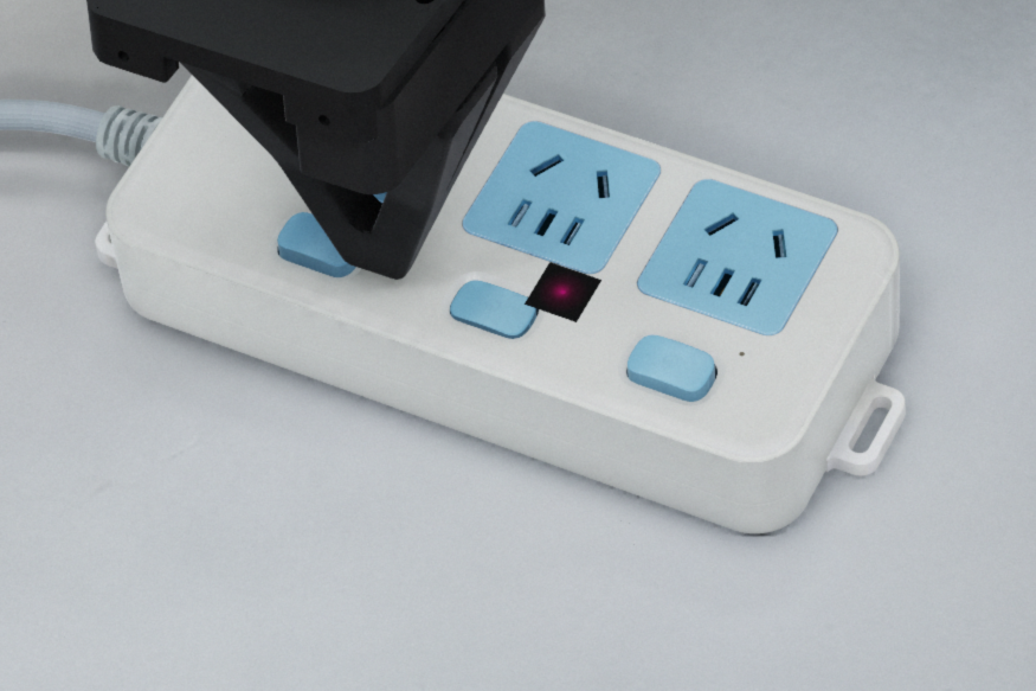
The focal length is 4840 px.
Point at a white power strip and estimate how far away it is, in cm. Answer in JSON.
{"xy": [643, 343], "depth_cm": 101.8}
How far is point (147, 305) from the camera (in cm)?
106.6
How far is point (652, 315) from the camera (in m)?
1.02
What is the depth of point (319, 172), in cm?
94.5
